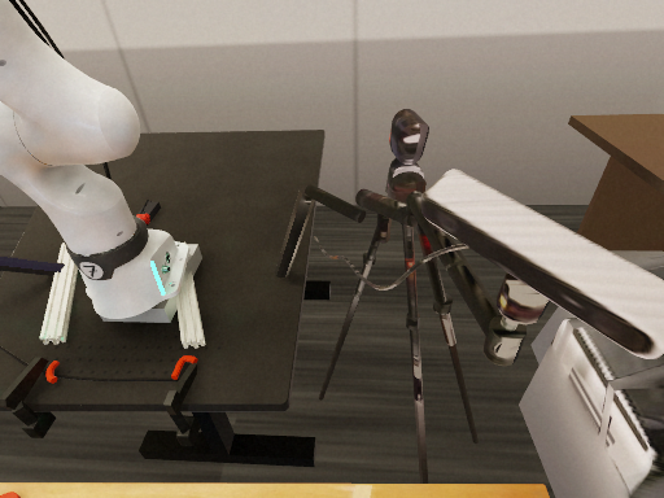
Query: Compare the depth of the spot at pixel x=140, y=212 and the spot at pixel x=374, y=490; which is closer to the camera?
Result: spot at pixel x=374, y=490
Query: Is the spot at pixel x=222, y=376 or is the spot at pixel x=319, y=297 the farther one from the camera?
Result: spot at pixel x=319, y=297
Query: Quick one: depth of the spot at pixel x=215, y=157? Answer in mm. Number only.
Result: 1359
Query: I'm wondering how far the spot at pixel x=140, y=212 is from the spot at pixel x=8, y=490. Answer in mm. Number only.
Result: 676
